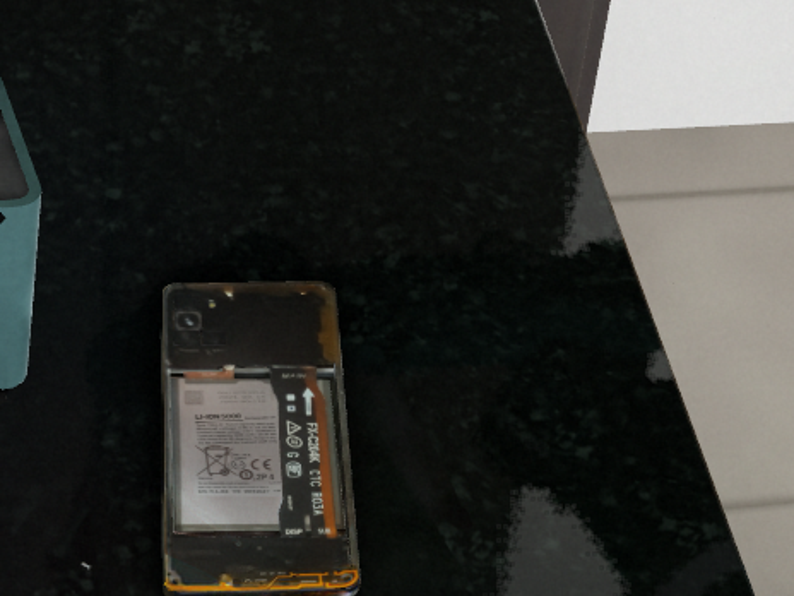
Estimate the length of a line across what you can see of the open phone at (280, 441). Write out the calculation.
Actual size ~ 7.1 cm
Endpoints: (161, 443), (349, 440)
Size in pixels = sqrt((349 - 161)**2 + (443 - 440)**2) = 188 px
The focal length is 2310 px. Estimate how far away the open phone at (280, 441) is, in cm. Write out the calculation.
Depth = focal length * actual size / size in pixels = 2310 * 7.1 / 188 = 87.2 cm
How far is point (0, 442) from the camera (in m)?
0.873
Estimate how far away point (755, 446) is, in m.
2.060
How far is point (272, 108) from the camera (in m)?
1.036
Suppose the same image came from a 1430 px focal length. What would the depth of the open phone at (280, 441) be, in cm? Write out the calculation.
Depth = focal length * actual size / size in pixels = 1430 * 7.1 / 188 = 54.0 cm
